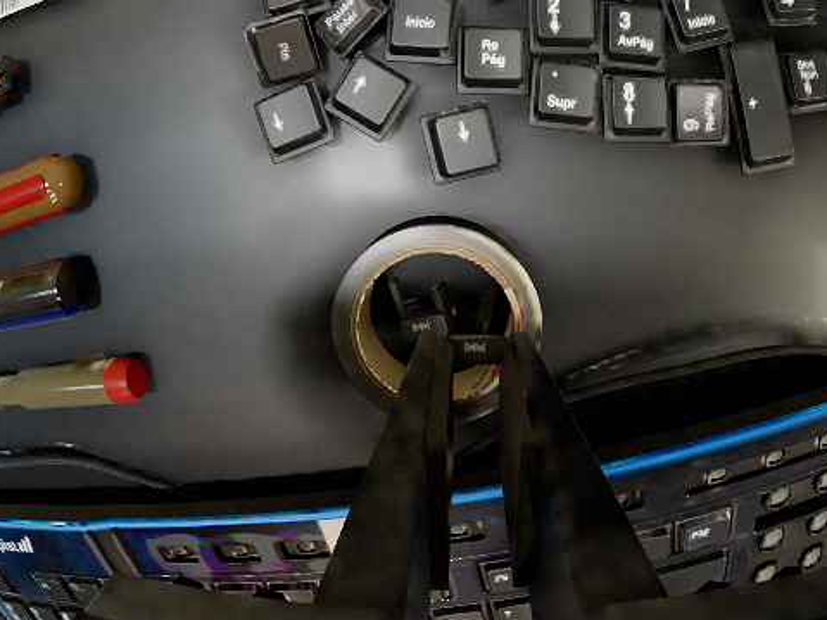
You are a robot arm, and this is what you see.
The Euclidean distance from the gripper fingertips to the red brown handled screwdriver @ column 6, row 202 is 14.6 cm.
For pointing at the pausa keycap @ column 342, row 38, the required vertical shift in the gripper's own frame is up.
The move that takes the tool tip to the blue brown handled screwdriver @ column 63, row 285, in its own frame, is 11.9 cm left, 2.2 cm up and 1.2 cm forward.
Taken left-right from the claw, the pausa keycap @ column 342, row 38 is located 3.2 cm left.
